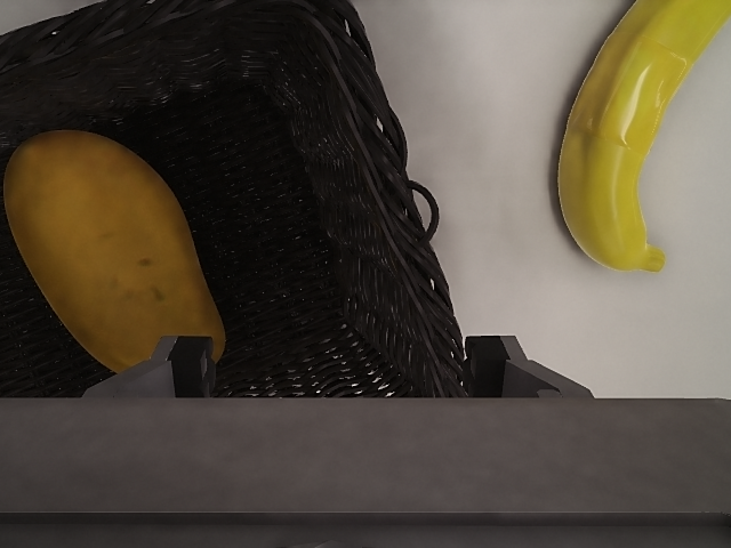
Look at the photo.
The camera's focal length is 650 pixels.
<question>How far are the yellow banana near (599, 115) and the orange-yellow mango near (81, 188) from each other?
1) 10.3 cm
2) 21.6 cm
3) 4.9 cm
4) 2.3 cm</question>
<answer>2)</answer>
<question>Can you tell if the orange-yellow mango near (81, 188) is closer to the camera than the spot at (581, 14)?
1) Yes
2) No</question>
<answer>1)</answer>
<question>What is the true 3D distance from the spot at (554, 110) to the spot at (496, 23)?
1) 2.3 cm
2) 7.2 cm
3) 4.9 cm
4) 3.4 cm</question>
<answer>3)</answer>
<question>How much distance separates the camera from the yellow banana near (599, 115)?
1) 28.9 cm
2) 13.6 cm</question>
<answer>1)</answer>
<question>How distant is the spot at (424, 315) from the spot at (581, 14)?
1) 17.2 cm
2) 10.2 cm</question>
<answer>1)</answer>
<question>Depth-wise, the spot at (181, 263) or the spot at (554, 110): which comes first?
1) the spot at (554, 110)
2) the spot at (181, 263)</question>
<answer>2)</answer>
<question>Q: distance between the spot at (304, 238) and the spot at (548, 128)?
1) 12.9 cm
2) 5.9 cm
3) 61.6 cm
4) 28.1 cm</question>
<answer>1)</answer>
